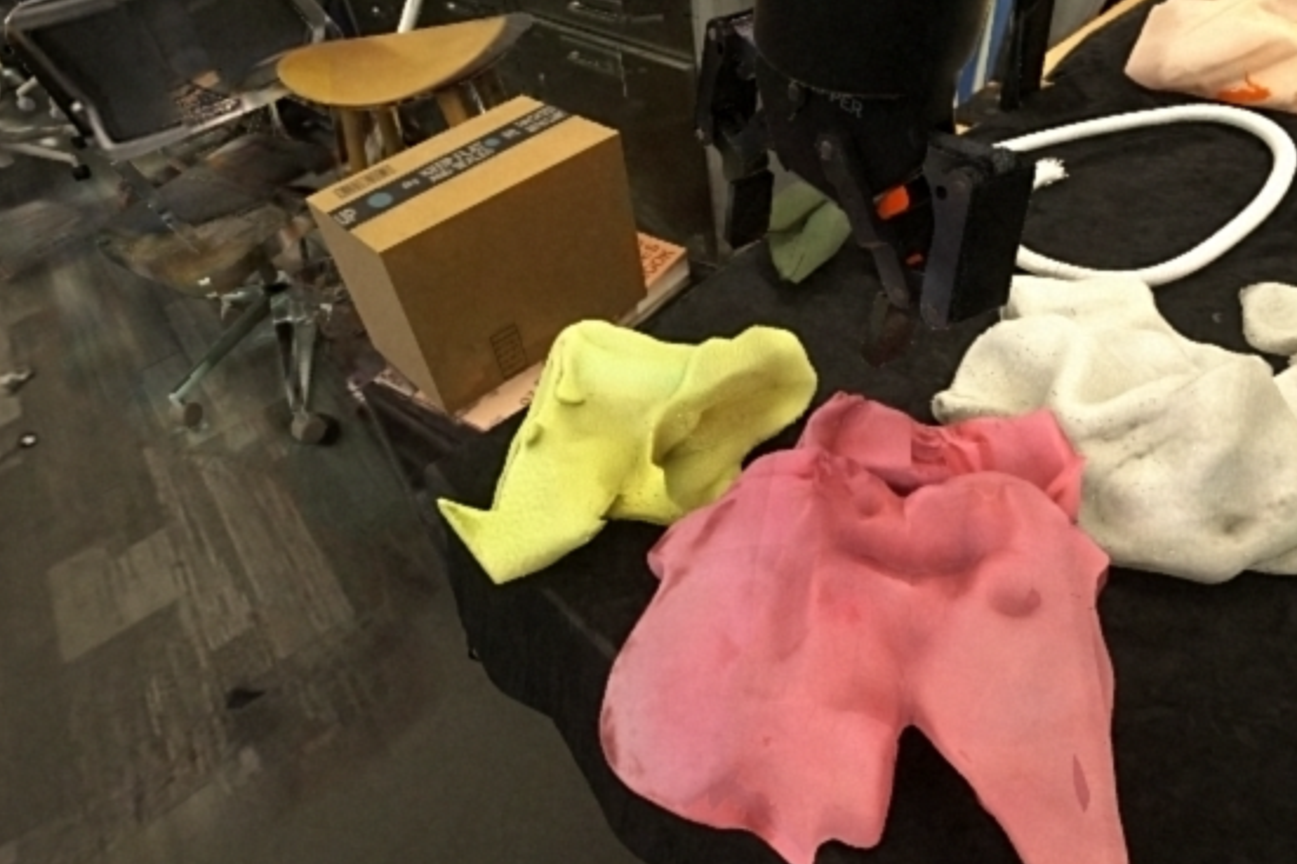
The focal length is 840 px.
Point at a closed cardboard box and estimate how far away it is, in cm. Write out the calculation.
Pixel: (547, 234)
Edges: (360, 315), (628, 187)
Span in pixels = sqrt((628 - 360)**2 + (315 - 187)**2) = 297 px
Real span ~ 38.7 cm
Depth = focal length * real span / span in pixels = 840 * 38.7 / 297 = 109.5 cm
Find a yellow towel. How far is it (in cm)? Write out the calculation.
Pixel: (667, 464)
Edges: (485, 570), (716, 339)
Span in pixels = sqrt((716 - 485)**2 + (570 - 339)**2) = 327 px
Real span ~ 18.2 cm
Depth = focal length * real span / span in pixels = 840 * 18.2 / 327 = 46.8 cm
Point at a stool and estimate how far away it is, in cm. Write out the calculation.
Pixel: (424, 71)
Edges: (329, 110), (531, 14)
Span in pixels = sqrt((531 - 329)**2 + (110 - 14)**2) = 224 px
Real span ~ 38.1 cm
Depth = focal length * real span / span in pixels = 840 * 38.1 / 224 = 142.9 cm
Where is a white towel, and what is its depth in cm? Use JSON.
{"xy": [1204, 429], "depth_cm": 36.4}
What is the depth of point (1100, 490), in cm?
39.6
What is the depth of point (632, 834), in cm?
51.5
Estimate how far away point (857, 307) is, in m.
0.585
